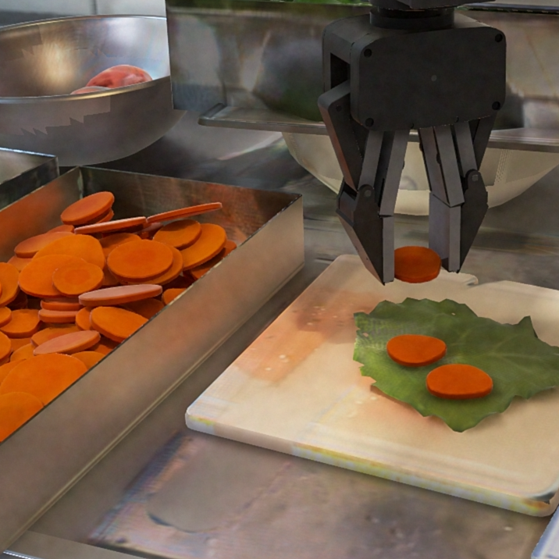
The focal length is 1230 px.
point-to-point distance the point at (86, 177)–the orange carrot slice at (142, 255) = 5.3 inches.
the orange carrot slice at (142, 255) observed depth = 28.2 inches.
lens-to-point at (86, 177) distance = 32.6 inches.
